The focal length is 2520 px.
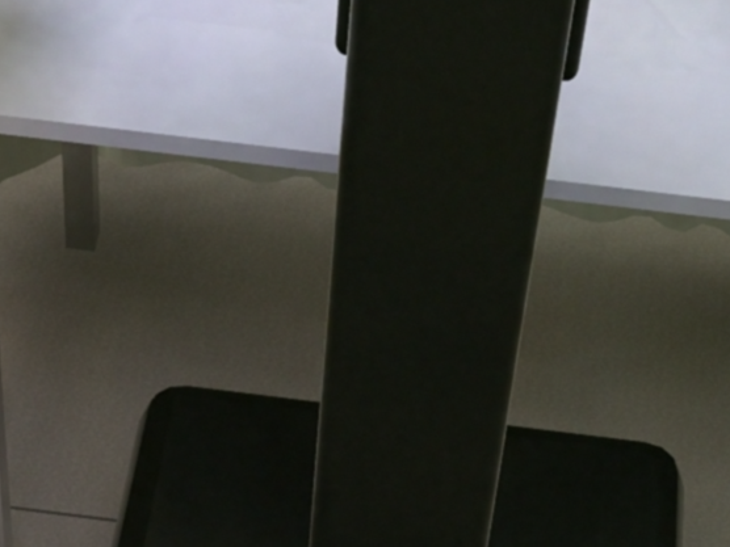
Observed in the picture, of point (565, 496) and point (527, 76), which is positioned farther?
point (565, 496)

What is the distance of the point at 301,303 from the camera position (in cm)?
304.1

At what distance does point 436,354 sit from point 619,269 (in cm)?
121.0

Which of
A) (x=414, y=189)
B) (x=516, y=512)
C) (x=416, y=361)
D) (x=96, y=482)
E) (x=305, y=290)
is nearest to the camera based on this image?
(x=414, y=189)

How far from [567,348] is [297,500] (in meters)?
0.569

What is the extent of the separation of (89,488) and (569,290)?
25.77 inches

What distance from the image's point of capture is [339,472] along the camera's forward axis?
2.046 meters

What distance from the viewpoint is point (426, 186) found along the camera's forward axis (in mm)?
1807

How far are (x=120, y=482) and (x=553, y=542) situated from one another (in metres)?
0.550

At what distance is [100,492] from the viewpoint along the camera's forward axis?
111.06 inches

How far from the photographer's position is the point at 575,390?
2970mm

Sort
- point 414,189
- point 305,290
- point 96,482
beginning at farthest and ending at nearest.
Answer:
point 305,290 > point 96,482 > point 414,189

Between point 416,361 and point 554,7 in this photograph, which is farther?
point 416,361

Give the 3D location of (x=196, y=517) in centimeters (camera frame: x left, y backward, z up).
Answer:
(17.0, -253.8, -24.7)

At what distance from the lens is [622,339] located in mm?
3032

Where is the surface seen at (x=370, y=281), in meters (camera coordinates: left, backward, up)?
(-0.004, -1.882, -0.006)

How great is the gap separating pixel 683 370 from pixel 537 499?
0.480 m

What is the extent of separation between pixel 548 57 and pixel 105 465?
126.7 centimetres

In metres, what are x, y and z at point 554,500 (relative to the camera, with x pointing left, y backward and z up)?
(-0.195, -2.583, -0.233)

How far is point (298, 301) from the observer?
9.985ft

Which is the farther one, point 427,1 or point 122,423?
point 122,423

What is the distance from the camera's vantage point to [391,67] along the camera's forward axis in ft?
5.674

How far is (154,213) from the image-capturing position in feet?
10.278
